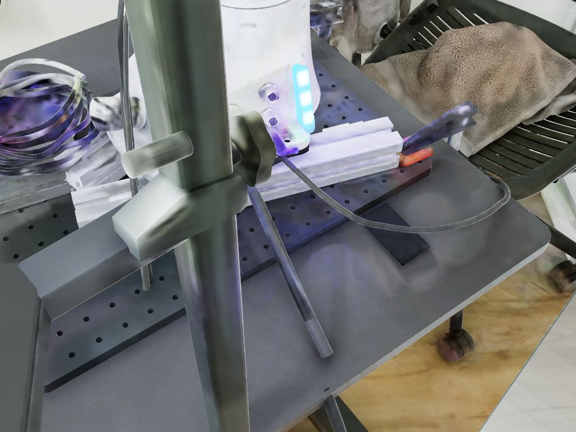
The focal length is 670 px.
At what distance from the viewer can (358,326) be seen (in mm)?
613

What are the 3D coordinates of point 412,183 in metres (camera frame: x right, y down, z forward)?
(0.134, -0.036, 0.721)

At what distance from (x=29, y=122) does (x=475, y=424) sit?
1.041m

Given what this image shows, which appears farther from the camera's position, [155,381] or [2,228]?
[2,228]

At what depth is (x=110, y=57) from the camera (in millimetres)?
851

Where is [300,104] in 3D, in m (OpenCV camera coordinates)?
(0.012, -0.104, 0.625)

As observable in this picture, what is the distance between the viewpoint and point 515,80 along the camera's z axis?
1.185 m

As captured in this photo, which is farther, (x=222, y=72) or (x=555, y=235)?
(x=555, y=235)

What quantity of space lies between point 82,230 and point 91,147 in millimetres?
396

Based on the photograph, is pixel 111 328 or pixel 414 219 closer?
pixel 111 328

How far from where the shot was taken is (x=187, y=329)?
1.991ft

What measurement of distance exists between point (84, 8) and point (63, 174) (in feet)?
3.024

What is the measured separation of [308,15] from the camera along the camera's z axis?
0.611 meters

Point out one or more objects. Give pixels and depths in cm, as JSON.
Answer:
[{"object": "cable coil", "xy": [30, 83], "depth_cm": 69.0}]

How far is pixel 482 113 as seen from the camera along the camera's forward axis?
1166mm

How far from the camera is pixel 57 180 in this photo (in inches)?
26.71

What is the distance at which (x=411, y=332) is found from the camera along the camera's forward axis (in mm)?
610

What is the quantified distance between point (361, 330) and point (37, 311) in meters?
0.379
